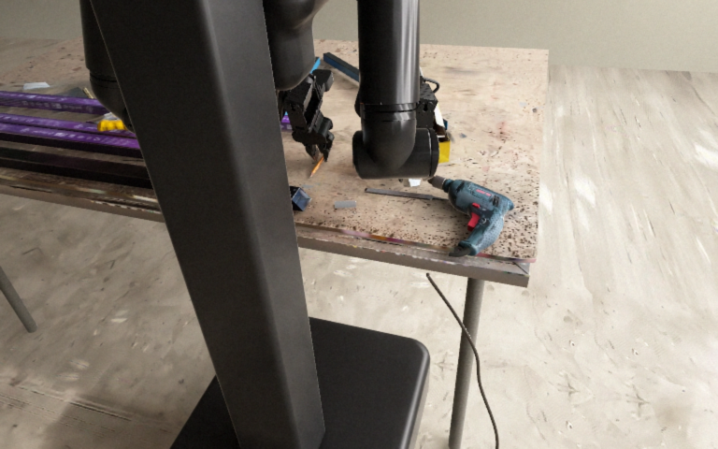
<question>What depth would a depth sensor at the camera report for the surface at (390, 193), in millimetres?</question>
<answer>1185 mm</answer>
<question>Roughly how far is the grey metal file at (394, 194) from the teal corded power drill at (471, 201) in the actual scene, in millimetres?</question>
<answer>187 mm</answer>
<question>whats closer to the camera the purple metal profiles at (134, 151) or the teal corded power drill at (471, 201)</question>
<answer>the teal corded power drill</answer>
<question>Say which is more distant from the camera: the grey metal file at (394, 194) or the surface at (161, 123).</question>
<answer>the grey metal file at (394, 194)</answer>
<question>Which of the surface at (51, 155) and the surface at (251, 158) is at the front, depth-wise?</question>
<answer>the surface at (251, 158)</answer>
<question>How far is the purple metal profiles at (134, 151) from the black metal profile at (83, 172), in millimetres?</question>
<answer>135 mm</answer>
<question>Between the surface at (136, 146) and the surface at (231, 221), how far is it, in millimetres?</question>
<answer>748 mm</answer>
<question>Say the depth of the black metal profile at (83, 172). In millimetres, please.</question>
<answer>1281 mm</answer>
